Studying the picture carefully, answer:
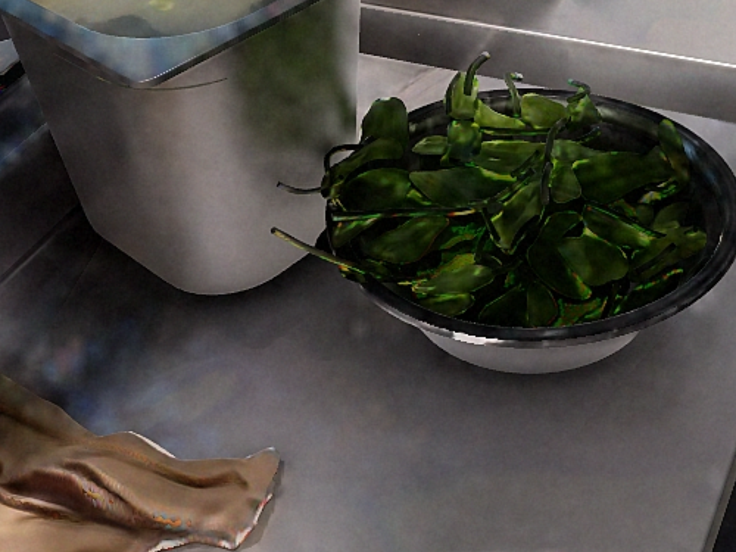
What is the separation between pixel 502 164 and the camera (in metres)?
0.523

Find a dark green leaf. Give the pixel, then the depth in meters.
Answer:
(596,258), 0.477 meters

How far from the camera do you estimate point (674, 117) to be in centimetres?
64.2

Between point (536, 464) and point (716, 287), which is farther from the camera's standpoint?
point (716, 287)

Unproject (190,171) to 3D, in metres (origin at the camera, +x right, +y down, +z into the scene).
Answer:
(-0.074, -0.043, 0.495)

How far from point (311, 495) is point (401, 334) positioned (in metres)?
0.096

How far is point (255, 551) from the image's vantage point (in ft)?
1.454

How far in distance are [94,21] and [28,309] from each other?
141 mm

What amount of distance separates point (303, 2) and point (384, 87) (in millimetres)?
228

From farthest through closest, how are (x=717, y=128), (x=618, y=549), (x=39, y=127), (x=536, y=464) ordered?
(x=717, y=128) > (x=39, y=127) > (x=536, y=464) > (x=618, y=549)

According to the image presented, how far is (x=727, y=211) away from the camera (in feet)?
1.608

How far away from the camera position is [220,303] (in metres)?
0.553

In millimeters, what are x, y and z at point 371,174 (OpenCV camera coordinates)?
(2, -45, 521)

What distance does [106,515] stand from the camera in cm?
44.5

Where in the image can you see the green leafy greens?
[521, 292]

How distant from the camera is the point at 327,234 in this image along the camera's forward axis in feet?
1.645

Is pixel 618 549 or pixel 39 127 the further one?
pixel 39 127

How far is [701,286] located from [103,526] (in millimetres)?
244

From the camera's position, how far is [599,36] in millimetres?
714
